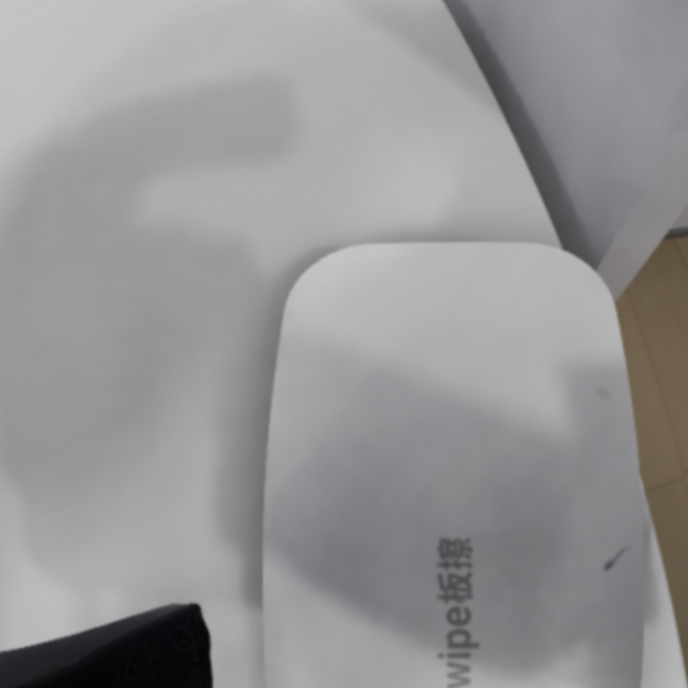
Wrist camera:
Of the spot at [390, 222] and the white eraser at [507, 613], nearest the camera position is the white eraser at [507, 613].
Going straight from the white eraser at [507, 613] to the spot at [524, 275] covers 57mm.
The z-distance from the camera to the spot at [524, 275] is 83mm.
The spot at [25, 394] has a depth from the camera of 126mm.
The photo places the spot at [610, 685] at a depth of 53mm.
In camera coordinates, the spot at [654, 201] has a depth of 97mm.
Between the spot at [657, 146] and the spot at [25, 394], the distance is 173mm.
